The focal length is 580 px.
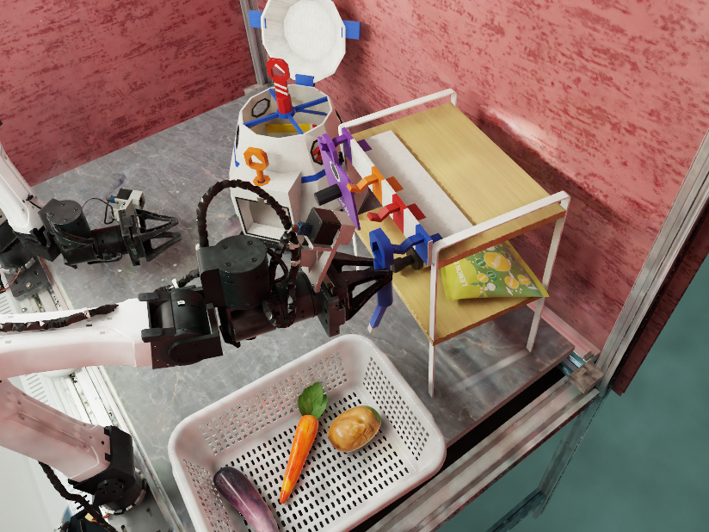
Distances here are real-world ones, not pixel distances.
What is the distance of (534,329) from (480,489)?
276 millimetres

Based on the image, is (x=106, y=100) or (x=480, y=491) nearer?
(x=480, y=491)

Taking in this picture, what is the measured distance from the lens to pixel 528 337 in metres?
1.038

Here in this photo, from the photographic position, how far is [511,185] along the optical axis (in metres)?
0.813

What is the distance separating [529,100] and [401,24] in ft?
0.986

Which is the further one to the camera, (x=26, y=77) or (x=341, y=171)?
(x=26, y=77)

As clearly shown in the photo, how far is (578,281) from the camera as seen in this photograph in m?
0.983

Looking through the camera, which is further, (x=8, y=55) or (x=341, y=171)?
(x=8, y=55)

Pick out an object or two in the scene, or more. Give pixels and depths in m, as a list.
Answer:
- eggplant [261, 521]: 0.825 m
- orange carrot [311, 405]: 0.937 m
- hook rack [436, 210]: 0.782 m

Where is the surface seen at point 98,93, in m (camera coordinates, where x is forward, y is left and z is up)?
(1.436, 0.626, 0.422)

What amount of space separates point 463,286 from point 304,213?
15.91 inches

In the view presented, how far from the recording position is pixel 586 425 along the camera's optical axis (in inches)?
44.42

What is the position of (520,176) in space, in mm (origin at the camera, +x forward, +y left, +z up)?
(825, -236, 127)

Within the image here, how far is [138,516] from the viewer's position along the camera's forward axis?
0.858m

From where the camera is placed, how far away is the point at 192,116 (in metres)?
1.627

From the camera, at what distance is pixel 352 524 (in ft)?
2.439

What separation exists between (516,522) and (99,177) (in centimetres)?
131.3

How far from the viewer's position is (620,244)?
86.6cm
